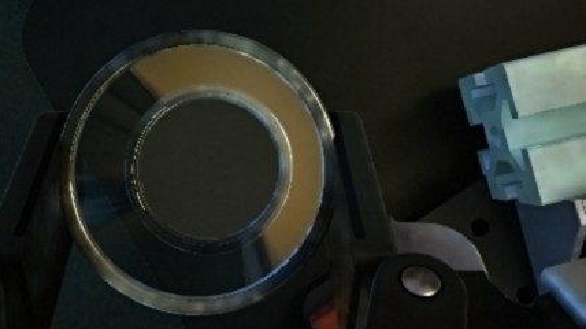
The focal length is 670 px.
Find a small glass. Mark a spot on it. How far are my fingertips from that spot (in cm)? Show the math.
Where the fingertips would meet: at (202, 141), depth: about 13.3 cm
Small glass: at (208, 195), depth: about 14.7 cm
Ahead = object depth - fingertip depth = 14.7 - 13.3 = 1.4 cm
Right of the fingertips: about 0.1 cm
Down from the fingertips: about 1.3 cm
Distance = sqrt(ahead^2 + right^2 + down^2) = sqrt(1.4^2 + 0.1^2 + 1.3^2) = 1.9 cm
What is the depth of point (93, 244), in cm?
11.5
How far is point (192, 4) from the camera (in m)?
0.235
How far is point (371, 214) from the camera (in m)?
0.100
